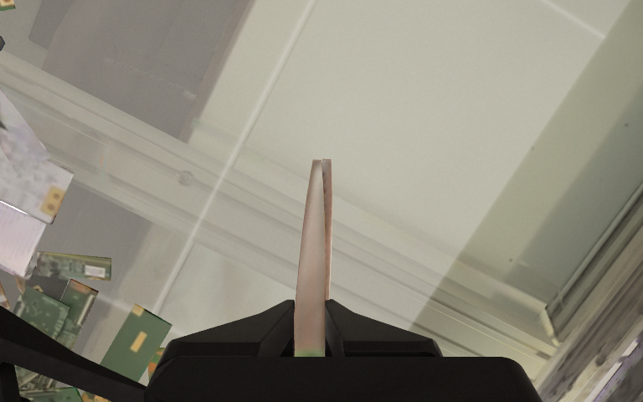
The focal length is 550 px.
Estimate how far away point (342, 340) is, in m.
0.11
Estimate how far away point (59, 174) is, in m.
0.42
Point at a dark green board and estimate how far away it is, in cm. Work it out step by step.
Location: (142, 347)
Edge pixels: (117, 333), (154, 355)
Size in pixels = √((154 - 117)² + (355 - 333)²) = 43 px
Actual size ≈ 3.5 cm
Depth = focal length × actual size / size in pixels = 550 × 3.5 / 43 = 44.8 cm
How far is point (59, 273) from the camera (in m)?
0.45
